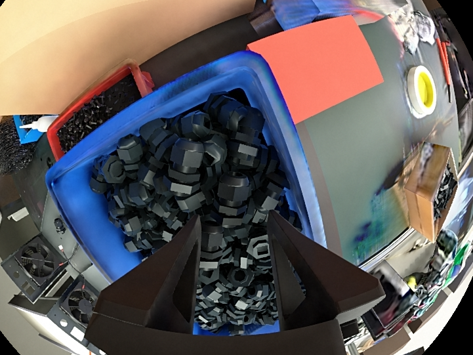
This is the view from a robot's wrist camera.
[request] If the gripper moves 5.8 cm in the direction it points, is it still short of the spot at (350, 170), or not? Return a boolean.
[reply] true
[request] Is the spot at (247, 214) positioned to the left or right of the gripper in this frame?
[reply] right
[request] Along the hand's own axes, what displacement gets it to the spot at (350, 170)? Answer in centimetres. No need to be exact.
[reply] 20 cm right, 5 cm down, 14 cm forward
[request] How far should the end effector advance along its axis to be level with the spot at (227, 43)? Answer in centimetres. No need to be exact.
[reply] roughly 19 cm
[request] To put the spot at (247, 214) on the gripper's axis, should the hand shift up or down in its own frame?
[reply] down
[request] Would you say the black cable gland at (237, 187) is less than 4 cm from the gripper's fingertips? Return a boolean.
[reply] true
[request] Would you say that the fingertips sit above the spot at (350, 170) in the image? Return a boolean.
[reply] false
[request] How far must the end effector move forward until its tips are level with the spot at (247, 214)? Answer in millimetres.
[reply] roughly 16 mm
